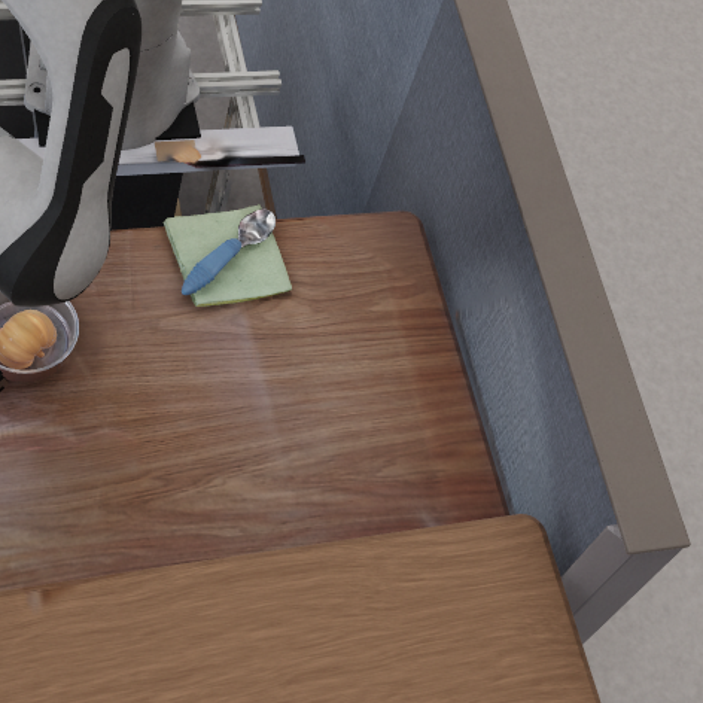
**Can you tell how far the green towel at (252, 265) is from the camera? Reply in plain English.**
Seen from the camera, the green towel at (252, 265) lies at a depth of 1.50 m.

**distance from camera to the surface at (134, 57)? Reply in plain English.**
As far as I can tell, the surface at (134, 57) is 1.03 m from the camera.

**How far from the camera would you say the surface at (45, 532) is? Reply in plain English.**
The surface at (45, 532) has a depth from the camera of 1.33 m.

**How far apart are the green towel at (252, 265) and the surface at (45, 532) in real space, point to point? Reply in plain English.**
The estimated distance from the surface at (45, 532) to the green towel at (252, 265) is 0.35 m.

